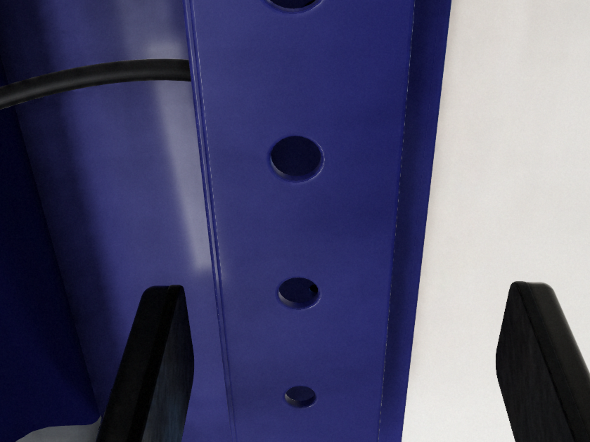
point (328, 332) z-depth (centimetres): 10.0
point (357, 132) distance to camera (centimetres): 8.1
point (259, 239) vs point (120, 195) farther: point (120, 195)
